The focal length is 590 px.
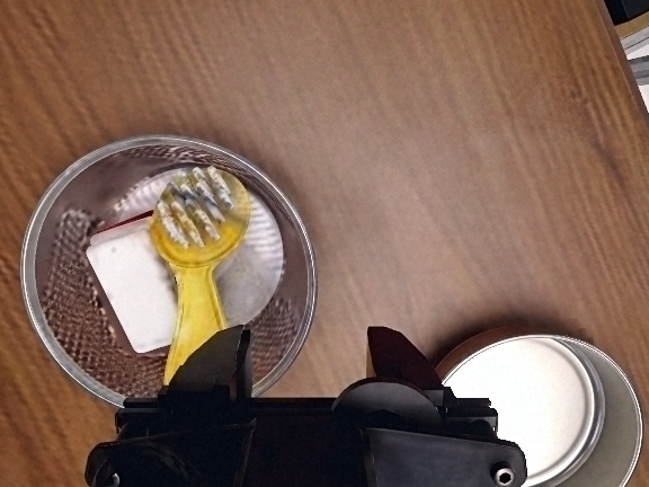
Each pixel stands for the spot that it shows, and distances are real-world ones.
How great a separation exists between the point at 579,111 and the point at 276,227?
14.8cm

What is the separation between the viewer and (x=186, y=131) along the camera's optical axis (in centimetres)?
26.5

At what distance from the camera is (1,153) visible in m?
0.26

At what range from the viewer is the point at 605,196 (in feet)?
0.91

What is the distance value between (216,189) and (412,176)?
9.0 centimetres

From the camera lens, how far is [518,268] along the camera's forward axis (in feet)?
0.93

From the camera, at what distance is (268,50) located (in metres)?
0.26

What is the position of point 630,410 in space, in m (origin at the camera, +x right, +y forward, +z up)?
(0.139, 0.270, -0.076)

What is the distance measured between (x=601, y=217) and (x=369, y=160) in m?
0.11

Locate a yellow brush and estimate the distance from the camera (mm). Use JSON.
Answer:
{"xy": [197, 233], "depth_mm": 252}

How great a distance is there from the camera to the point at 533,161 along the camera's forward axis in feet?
0.90

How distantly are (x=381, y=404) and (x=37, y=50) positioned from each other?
8.64 inches

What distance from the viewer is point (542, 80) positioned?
0.27 meters

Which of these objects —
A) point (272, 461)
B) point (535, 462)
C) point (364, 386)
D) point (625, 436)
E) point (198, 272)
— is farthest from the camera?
point (535, 462)

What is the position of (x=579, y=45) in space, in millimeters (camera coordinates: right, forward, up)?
(114, 264, 88)

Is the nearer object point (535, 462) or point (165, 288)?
point (165, 288)

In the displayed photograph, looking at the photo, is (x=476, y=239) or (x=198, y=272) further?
(x=476, y=239)

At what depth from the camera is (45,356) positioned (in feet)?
0.93
